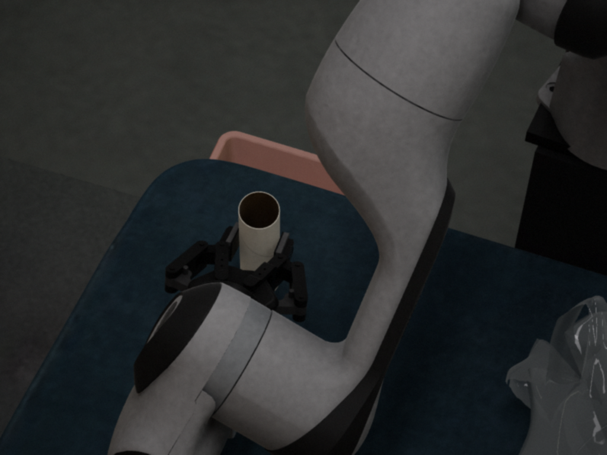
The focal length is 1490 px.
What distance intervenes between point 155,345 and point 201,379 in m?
0.047

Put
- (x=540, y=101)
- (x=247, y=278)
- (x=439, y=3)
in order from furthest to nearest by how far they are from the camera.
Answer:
(x=540, y=101) > (x=247, y=278) > (x=439, y=3)

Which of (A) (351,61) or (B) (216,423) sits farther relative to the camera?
(B) (216,423)

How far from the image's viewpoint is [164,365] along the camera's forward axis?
112.8 cm

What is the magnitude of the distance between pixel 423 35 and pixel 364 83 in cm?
5.3

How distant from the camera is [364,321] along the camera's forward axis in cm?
111.6

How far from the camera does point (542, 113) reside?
162.9cm

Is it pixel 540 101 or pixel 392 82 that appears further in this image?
pixel 540 101

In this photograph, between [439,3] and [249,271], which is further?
[249,271]

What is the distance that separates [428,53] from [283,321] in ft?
0.835

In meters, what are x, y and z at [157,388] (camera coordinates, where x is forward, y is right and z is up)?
(1.136, -0.111, -0.123)

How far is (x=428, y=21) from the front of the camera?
1.014m

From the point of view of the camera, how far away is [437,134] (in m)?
1.051

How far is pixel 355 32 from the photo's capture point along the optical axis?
104.1 cm

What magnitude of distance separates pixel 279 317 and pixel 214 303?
5.8 centimetres

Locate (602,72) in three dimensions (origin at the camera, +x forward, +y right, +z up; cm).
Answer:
(151.5, 30.4, 15.8)

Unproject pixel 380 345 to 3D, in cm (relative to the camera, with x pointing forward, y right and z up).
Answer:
(111.6, 5.8, -8.8)

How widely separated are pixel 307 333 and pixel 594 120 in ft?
1.771

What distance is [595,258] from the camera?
5.589ft

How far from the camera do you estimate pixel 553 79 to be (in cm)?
165.6

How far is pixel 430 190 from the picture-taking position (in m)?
1.071

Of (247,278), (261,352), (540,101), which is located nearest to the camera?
(261,352)

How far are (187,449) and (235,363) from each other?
7.9 cm
